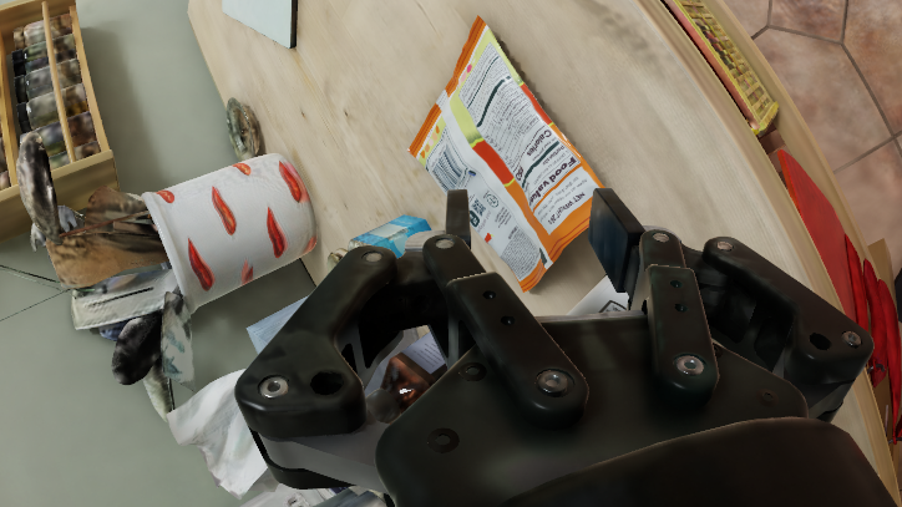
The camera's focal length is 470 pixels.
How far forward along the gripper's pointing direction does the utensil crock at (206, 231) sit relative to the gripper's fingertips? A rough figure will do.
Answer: 0.23 m.
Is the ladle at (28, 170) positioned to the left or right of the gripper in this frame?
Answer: Left.
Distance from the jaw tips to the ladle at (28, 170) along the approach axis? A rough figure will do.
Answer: 0.13 m.
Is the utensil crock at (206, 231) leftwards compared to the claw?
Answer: Yep.
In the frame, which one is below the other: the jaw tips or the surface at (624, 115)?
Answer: The jaw tips.
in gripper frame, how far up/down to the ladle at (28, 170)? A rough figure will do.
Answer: Down 0.02 m.
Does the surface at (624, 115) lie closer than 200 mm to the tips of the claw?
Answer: Yep.
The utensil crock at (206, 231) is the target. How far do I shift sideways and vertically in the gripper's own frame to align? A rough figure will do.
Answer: Left 0.28 m and down 0.13 m.
